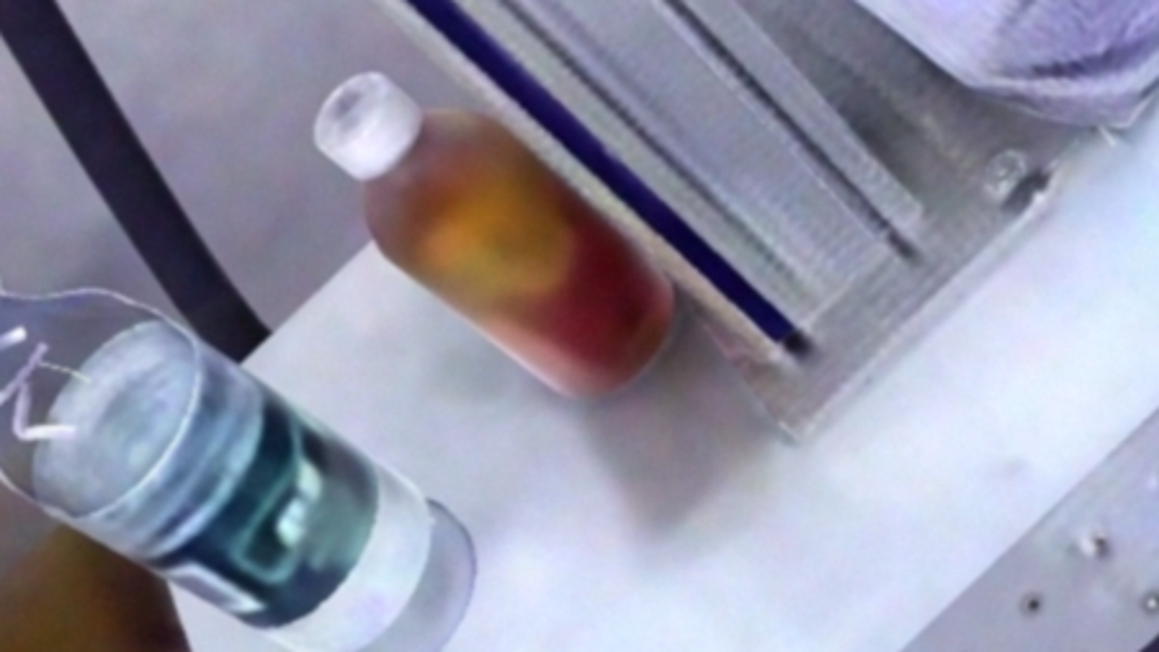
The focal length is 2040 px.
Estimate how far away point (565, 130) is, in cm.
56.9
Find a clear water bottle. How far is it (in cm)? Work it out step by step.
Location: (88, 359)
Opposite edges: (143, 566), (265, 384)
Size in pixels = √((265 - 143)² + (566 - 384)²) = 219 px
Actual size ≈ 6.2 cm
Distance from the camera = focal length × actual size / size in pixels = 2040 × 6.2 / 219 = 57.8 cm
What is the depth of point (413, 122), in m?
0.618
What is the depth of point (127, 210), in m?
0.796
